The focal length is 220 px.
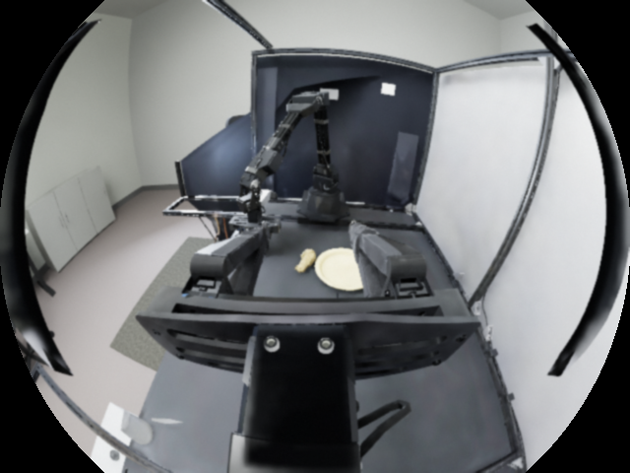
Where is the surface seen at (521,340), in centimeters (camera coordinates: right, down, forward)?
(45.5, 22.9, 28.6)

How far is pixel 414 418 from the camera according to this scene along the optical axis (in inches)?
10.58

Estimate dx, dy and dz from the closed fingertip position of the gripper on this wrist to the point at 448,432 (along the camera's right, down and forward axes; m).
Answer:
(0.248, 0.369, 0.061)

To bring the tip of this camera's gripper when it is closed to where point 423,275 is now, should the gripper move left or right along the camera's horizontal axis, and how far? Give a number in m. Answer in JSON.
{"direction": "right", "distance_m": 0.055}

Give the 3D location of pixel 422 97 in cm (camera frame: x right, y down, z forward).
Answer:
(45.1, -58.2, 70.3)

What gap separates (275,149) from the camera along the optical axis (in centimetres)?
52.1

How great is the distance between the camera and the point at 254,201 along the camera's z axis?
20.95 inches

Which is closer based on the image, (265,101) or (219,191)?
(265,101)

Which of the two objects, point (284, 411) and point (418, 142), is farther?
point (418, 142)

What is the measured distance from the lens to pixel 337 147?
38.16 inches

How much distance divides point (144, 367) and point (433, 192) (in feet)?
5.878

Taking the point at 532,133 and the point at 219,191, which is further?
the point at 219,191

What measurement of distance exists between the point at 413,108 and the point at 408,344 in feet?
3.152

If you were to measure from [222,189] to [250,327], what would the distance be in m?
1.076

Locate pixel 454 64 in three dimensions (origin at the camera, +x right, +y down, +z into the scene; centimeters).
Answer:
(47.7, -58.8, 47.0)

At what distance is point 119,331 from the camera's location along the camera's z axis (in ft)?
3.203

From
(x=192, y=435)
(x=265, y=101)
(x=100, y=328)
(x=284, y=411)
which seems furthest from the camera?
(x=100, y=328)

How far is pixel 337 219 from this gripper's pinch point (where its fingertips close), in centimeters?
61.4

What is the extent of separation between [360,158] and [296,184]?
0.329 meters

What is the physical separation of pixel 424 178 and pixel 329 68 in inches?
25.09

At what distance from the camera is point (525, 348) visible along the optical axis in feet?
0.875

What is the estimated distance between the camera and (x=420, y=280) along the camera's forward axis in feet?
0.318

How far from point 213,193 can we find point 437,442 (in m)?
1.242

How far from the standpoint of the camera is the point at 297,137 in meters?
0.911

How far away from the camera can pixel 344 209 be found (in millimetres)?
848

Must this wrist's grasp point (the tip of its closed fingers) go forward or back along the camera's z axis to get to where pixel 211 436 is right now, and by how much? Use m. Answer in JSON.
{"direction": "forward", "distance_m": 0.060}

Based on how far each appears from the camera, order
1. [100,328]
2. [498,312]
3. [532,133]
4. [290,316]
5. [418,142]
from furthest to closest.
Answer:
[100,328] → [418,142] → [498,312] → [532,133] → [290,316]
